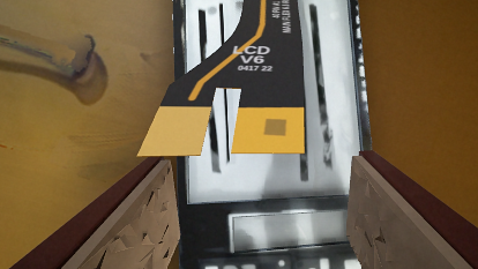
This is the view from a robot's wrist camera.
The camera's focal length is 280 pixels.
The TCP must translate sideways to align with the spot at column 49, row 16, by 9.0cm to the left.
With the gripper as reference, the spot at column 181, row 248 sits to the left.
The tool-frame vertical offset from the gripper line to the spot at column 49, row 16 comes out to 5.0cm up.
Going by the hand-eye camera, the hand must shift toward the spot at column 181, row 248 down.
